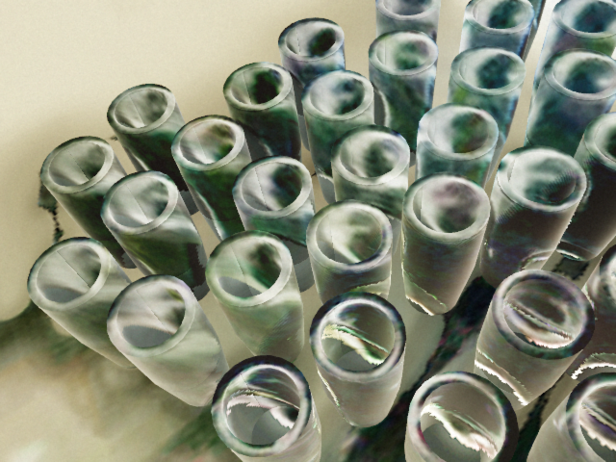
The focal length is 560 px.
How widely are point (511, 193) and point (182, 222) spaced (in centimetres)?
9.7

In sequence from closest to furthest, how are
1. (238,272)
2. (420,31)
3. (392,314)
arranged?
(392,314)
(238,272)
(420,31)

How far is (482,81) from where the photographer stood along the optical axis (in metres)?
0.20

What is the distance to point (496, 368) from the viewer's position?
14.8cm

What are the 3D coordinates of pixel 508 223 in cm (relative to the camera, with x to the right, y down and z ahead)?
(5.8, -0.2, 16.3)

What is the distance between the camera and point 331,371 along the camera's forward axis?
13.4 centimetres

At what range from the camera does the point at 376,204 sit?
17.1cm

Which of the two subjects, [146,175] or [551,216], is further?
[146,175]

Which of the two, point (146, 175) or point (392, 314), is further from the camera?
point (146, 175)

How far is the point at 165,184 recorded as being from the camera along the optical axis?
0.17 meters

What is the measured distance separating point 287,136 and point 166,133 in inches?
1.63

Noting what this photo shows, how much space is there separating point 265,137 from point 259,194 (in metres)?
0.03

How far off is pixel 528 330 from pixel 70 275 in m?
0.14

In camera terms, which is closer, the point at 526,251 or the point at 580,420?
the point at 580,420

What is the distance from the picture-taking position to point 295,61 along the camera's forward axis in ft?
0.65

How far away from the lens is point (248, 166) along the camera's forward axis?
6.76 inches

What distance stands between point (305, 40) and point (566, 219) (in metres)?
0.11

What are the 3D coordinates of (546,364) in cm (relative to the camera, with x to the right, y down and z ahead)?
(5.6, 3.1, 13.3)

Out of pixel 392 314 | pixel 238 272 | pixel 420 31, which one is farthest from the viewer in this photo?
pixel 420 31

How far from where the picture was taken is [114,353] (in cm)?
17.9

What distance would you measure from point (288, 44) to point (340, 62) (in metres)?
0.02

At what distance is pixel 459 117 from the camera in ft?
0.59

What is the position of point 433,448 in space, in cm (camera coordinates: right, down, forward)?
(3.4, 5.9, 15.2)
